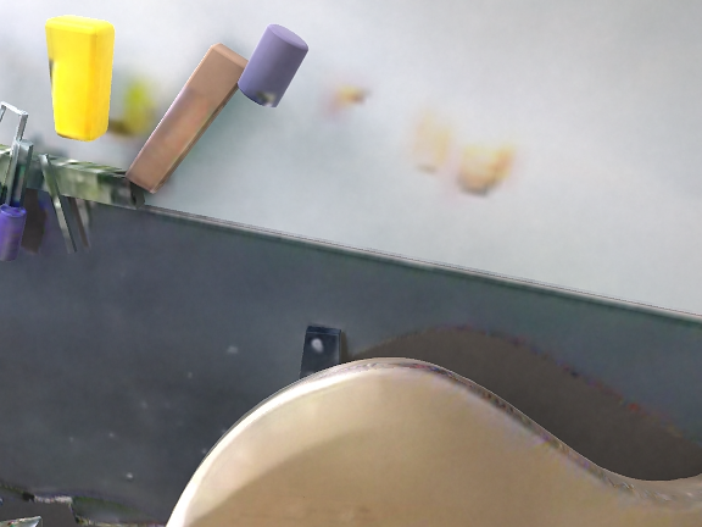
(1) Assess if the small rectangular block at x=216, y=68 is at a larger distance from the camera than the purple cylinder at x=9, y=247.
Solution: Nope
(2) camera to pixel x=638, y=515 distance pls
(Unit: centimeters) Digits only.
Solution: 35.4
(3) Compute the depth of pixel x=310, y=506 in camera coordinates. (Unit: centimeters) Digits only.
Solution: 34.1
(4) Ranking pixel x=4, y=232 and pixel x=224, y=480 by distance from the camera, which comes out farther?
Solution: pixel x=4, y=232
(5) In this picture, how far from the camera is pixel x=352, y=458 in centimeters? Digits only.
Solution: 34.4
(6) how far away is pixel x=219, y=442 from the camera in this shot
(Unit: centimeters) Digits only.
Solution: 34.9
